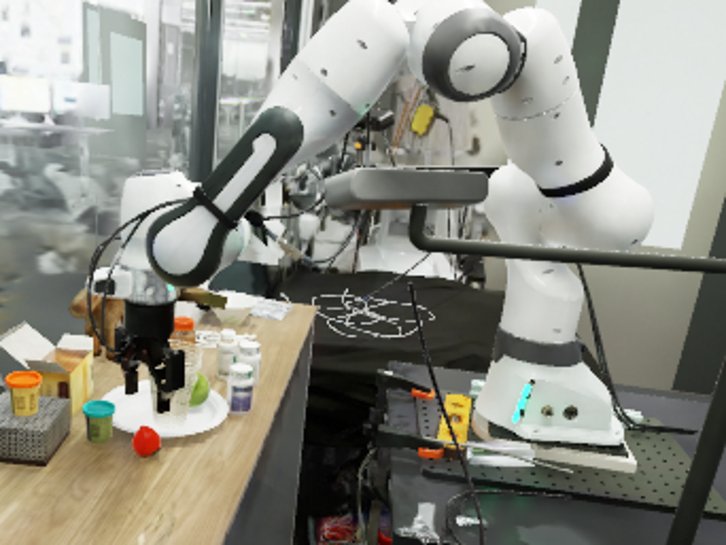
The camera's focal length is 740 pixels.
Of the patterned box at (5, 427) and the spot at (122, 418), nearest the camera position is the patterned box at (5, 427).
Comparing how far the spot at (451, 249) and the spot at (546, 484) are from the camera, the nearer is the spot at (451, 249).
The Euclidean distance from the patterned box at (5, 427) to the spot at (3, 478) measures three inches.
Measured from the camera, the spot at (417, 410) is fifty inches away.
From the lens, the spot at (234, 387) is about fifty inches away.
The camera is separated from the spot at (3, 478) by thirty-nine inches.
